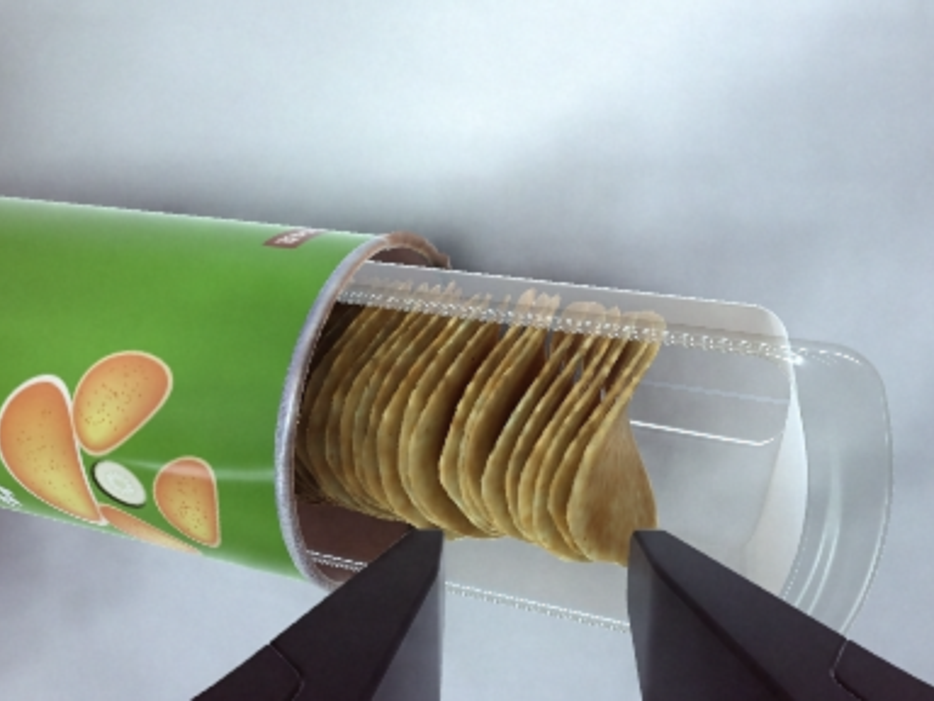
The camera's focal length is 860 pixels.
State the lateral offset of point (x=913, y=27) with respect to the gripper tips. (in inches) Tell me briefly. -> Approximately 2.9 inches to the right.
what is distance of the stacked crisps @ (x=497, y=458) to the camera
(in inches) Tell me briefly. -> Around 5.6 inches.
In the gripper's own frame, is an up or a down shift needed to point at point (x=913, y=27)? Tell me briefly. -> Move up.
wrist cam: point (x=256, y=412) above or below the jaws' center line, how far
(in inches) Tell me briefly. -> Roughly 0.4 inches up.
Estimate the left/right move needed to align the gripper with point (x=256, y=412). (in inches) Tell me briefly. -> Looks like 1.6 inches to the left.
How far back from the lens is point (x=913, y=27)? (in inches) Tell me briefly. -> That's 6.2 inches.
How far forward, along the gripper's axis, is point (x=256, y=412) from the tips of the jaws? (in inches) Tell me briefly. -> Still 1.3 inches.
